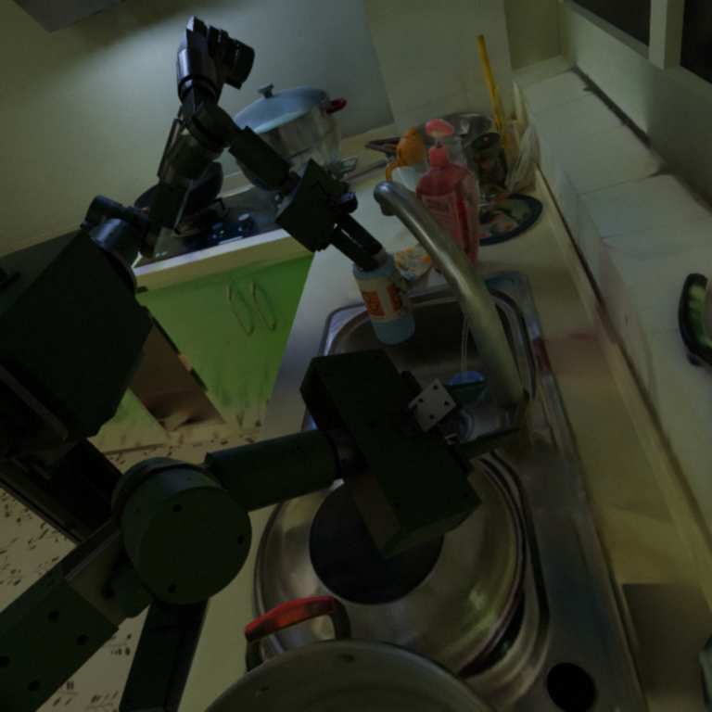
The nearer to the camera, of the faucet seen at x=475, y=289 and the spot at x=456, y=144, is the faucet seen at x=475, y=289.
Seen from the camera, the spot at x=219, y=183 lies at a depth of 160cm.
Of the pair the spot at x=250, y=200 and the spot at x=117, y=332, the one farther out is the spot at x=250, y=200.
